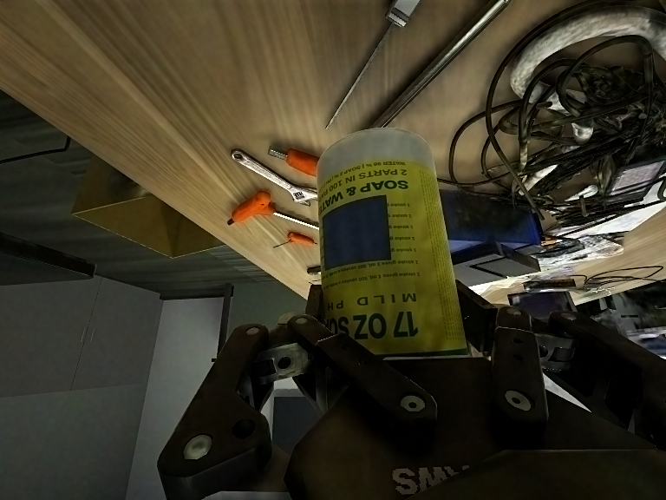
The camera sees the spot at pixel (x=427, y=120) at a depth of 30.1 centimeters.
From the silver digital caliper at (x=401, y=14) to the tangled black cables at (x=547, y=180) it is 30.5 centimeters.
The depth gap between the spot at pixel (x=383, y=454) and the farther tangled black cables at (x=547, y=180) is 31.8 centimeters.
